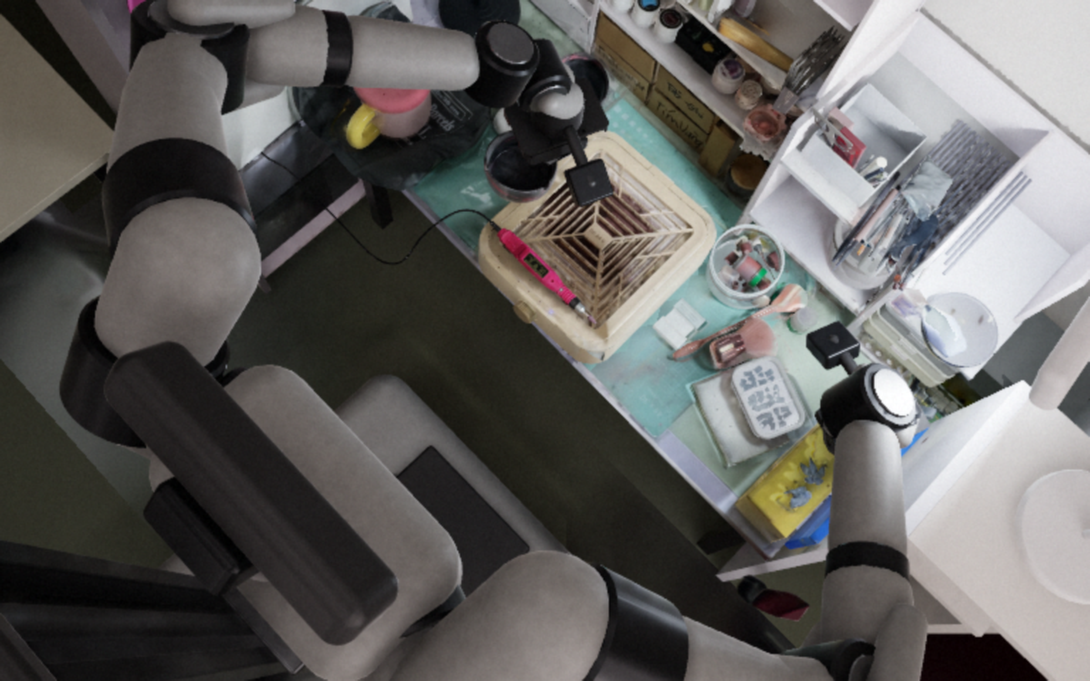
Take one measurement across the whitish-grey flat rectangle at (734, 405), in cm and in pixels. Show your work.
Physical size ≈ 11.1 cm
Edge pixels: (718, 373), (759, 455)
Size in pixels = √((759 - 718)² + (455 - 373)²) = 92 px
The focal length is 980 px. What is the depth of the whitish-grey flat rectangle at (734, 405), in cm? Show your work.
Distance = focal length × physical size / size in pixels = 980 × 11.1 / 92 = 118.2 cm
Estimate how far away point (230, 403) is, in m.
0.49
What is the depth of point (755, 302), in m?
1.24
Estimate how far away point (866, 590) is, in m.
0.74
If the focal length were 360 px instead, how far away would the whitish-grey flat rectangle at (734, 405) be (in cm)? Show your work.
Distance = focal length × physical size / size in pixels = 360 × 11.1 / 92 = 43.4 cm
